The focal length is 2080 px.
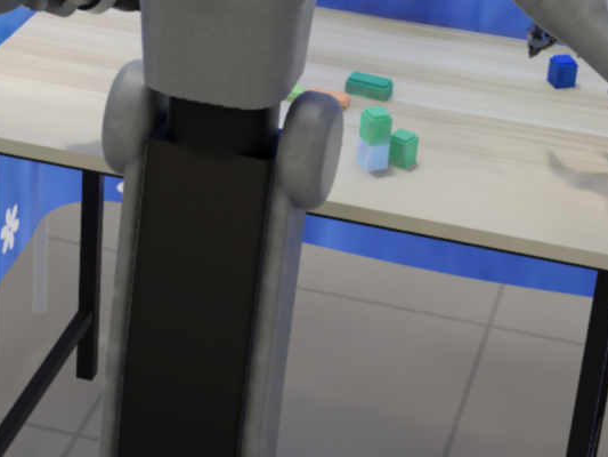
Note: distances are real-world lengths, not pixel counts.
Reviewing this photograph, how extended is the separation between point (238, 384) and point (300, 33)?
445 millimetres

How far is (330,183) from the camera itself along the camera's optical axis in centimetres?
251.7

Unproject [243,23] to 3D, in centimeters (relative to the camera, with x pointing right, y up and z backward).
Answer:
(-6.7, 22.8, -231.8)

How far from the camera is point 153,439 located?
2592mm

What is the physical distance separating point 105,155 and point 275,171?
0.690ft

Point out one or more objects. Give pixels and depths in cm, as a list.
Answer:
- light blue brick [365, 157]: 280.2 cm
- dark blue square brick [567, 70]: 306.8 cm
- dark green flat brick [369, 90]: 299.9 cm

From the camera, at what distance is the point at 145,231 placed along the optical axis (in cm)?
250.5

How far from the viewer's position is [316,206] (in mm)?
2487

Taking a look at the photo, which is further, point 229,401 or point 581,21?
point 229,401

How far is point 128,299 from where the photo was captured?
2.553 m

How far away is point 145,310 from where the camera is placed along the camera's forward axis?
2536mm

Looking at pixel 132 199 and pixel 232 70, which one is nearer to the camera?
pixel 232 70

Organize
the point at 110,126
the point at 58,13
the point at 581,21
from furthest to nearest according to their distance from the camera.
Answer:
the point at 58,13, the point at 110,126, the point at 581,21

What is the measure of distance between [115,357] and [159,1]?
48.3cm

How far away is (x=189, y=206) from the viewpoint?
97.73 inches

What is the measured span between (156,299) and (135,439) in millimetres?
192

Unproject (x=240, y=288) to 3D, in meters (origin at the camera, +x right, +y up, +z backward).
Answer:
(-0.077, -0.072, -2.499)

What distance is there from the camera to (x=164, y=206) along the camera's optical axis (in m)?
2.490
